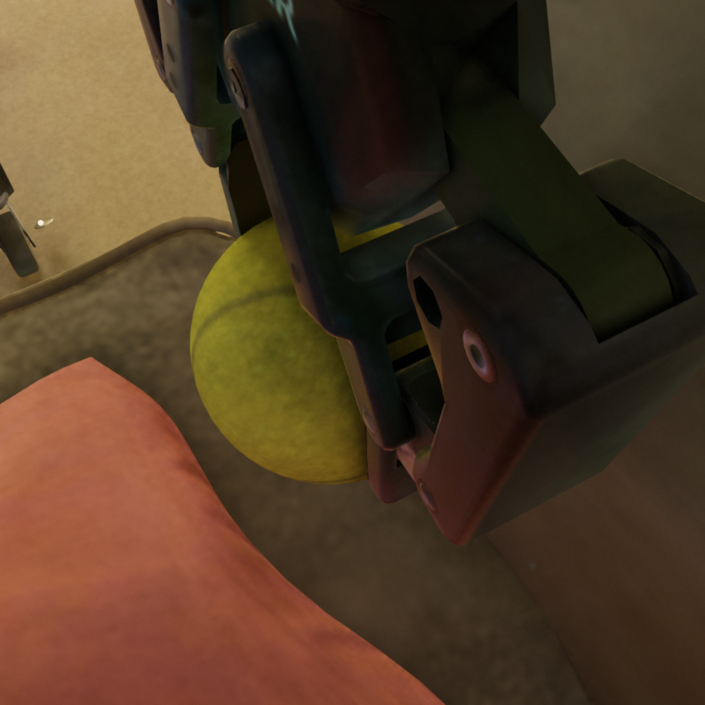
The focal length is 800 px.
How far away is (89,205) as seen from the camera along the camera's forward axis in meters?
0.854

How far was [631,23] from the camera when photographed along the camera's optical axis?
0.621 ft

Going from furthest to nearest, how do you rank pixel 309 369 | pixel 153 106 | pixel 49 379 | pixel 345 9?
pixel 153 106 → pixel 49 379 → pixel 309 369 → pixel 345 9

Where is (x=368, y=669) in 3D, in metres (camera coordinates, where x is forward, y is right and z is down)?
(0.218, 0.004, 0.086)

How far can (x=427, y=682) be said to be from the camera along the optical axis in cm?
30.2

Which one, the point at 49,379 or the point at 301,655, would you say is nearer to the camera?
the point at 301,655

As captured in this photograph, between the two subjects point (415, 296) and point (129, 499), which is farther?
point (129, 499)

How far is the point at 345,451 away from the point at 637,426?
75 mm

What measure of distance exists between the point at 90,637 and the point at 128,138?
2.581ft

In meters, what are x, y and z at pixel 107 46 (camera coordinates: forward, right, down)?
(0.945, -0.289, -0.362)

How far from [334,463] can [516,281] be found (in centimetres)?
10.1

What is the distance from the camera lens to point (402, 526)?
1.058ft

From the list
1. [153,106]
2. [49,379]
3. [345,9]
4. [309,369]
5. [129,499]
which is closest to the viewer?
[345,9]

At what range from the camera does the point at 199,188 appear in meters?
0.873

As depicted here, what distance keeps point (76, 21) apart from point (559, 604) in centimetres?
91.4

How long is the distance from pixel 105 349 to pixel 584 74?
0.751 ft

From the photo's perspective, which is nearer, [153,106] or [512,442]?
[512,442]

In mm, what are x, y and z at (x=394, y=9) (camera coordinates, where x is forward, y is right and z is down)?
(73, 4, -31)

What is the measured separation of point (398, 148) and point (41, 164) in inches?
34.61

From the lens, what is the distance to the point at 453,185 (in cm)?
8.5

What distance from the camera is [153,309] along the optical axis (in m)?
0.351

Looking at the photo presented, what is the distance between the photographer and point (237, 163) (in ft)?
0.557

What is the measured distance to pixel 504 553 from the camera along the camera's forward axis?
1.054 ft
